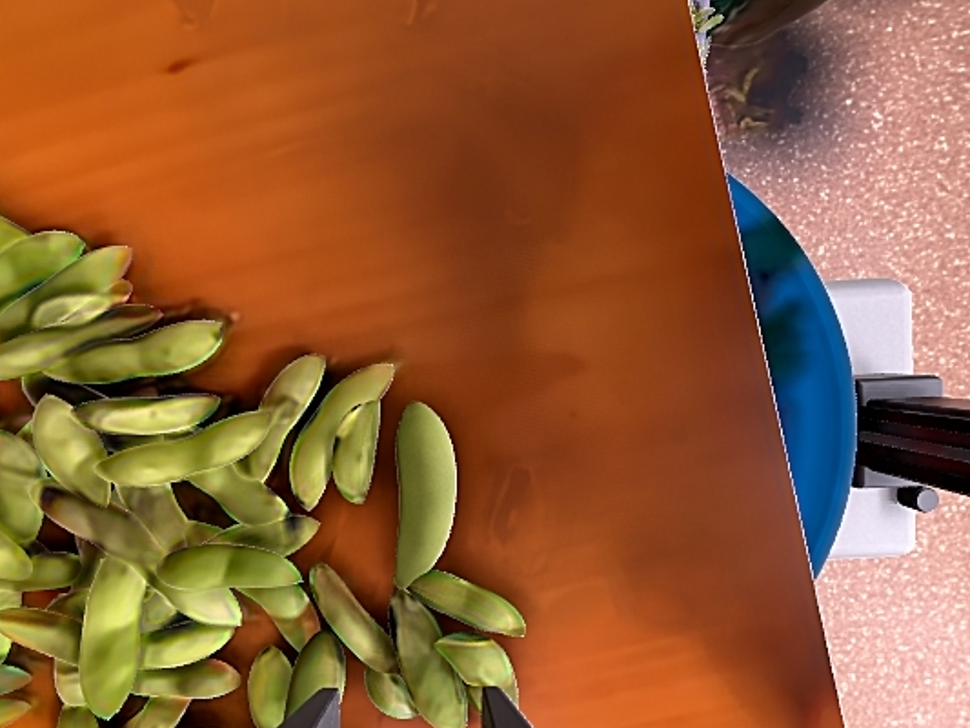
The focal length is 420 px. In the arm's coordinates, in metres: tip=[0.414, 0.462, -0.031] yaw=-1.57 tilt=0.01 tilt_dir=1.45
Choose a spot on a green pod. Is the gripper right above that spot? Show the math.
Green pod: at (430, 479)
Going straight down, the gripper lands at: (424, 580)
Offset right in the image ≈ 0.001 m
Offset up in the image ≈ 0.027 m
Image right, in the arm's axes = (cos(yaw), sin(yaw)) = (cos(-1.57), sin(-1.57)) = (0.001, -1.000)
Image up, in the arm's axes = (-sin(yaw), cos(yaw)) = (1.000, 0.001)
Move = offset right × image right + offset up × image up = 0.001 × (0.001, -1.000) + 0.027 × (1.000, 0.001) = (0.027, -0.001) m
New position = tip + move = (0.414, 0.462) + (0.027, -0.001) = (0.441, 0.461) m
Distance to move = √(0.027² + (-0.001)²) = 0.027 m
Lined up (within 0.02 m)? 0.027 ≥ 0.02, so no
